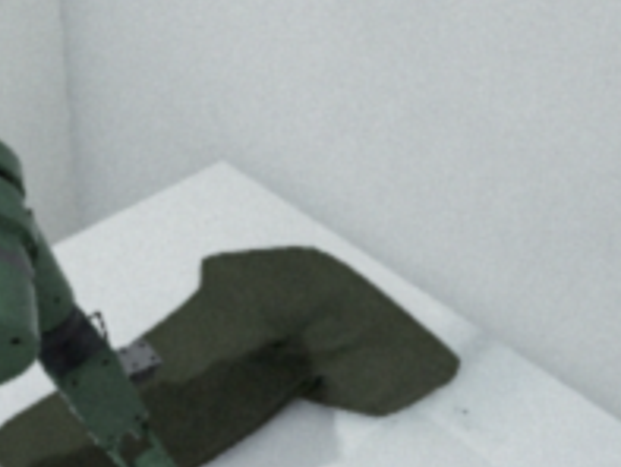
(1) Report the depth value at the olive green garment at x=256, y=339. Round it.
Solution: The camera is 33 inches from the olive green garment at x=256, y=339.
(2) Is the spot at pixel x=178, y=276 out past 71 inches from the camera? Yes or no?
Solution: no
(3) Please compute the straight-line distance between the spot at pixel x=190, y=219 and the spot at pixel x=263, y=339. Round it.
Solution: Looks like 10 inches.
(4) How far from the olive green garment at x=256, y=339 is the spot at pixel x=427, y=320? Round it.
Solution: Just about 9 inches.
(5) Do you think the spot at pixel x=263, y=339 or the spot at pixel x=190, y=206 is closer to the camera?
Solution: Closer: the spot at pixel x=263, y=339
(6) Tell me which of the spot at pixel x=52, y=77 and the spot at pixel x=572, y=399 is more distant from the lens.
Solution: The spot at pixel x=52, y=77 lies farther out.
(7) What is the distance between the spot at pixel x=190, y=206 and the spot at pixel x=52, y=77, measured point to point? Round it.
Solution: It's about 18 inches.
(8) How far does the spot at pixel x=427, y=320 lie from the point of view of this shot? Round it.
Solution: Estimated at 37 inches.
